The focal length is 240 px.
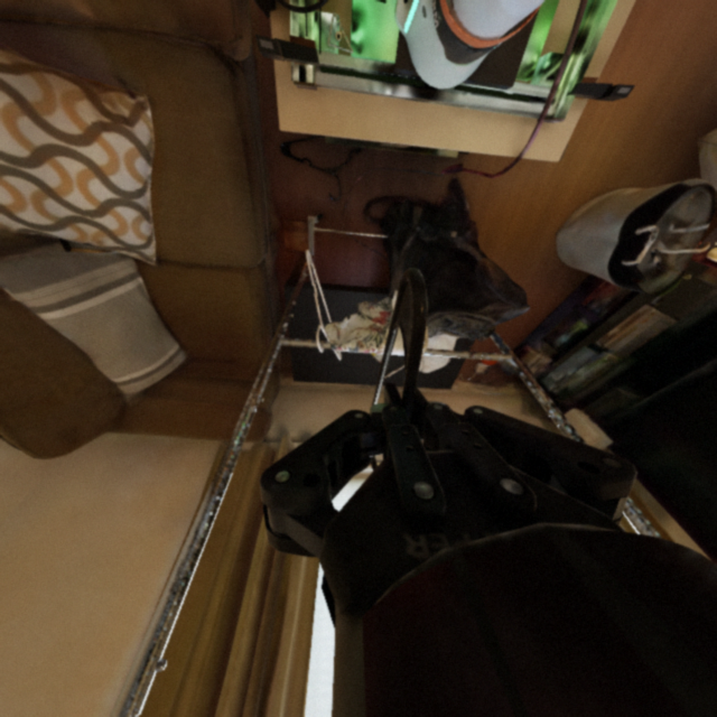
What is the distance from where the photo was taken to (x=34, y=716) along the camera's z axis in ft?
2.40

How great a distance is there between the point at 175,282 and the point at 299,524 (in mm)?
1208

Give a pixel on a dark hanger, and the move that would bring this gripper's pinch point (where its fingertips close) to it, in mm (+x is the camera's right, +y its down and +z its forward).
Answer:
(417, 308), offset (-2, -50, -60)

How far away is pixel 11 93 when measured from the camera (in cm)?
51.5

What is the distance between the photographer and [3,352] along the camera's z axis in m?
0.78

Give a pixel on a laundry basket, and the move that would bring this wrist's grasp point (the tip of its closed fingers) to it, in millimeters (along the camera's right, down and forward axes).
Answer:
(644,259), offset (1402, -522, 1040)

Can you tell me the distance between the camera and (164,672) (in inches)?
29.11

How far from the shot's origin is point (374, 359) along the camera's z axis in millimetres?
1253

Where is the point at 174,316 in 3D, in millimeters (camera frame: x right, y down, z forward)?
(-824, -188, 1083)

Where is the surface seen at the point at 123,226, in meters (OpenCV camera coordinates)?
(-0.707, -0.397, 0.731)

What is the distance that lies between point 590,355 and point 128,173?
2.19 metres

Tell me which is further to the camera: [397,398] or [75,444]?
[75,444]

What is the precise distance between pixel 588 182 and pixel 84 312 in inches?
85.53

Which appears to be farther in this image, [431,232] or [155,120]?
[431,232]

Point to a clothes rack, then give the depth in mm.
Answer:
(171, 596), 277 mm

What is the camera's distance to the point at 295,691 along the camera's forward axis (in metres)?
0.70

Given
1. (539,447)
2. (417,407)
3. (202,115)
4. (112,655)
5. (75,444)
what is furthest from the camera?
(75,444)

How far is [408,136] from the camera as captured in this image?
0.51m

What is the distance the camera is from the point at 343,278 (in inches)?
56.70

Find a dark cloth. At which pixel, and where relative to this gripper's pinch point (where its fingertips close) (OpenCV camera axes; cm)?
[474, 310], offset (34.7, -18.1, 61.3)

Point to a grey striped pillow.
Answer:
(85, 297)

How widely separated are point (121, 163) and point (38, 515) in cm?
156.5
